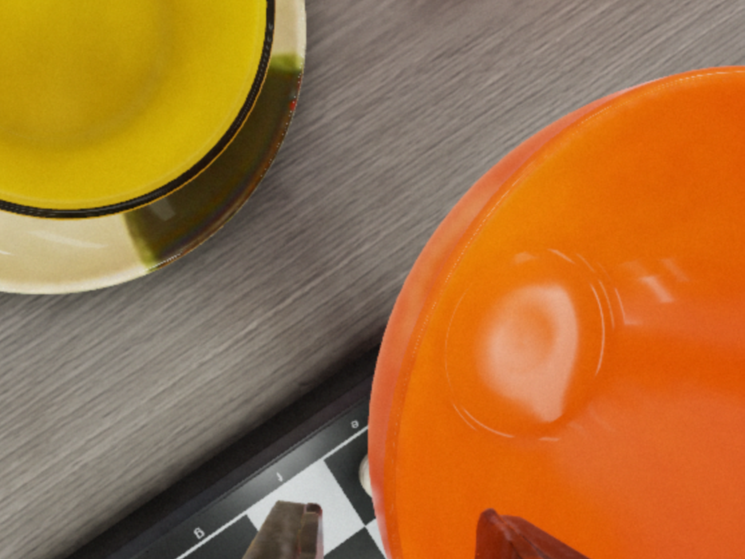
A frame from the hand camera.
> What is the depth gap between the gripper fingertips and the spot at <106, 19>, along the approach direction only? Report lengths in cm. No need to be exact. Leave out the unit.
17
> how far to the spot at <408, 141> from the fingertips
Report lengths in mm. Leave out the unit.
201
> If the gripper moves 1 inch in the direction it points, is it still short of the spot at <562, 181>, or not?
yep
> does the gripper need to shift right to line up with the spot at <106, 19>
nope
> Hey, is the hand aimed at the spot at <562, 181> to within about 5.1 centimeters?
yep
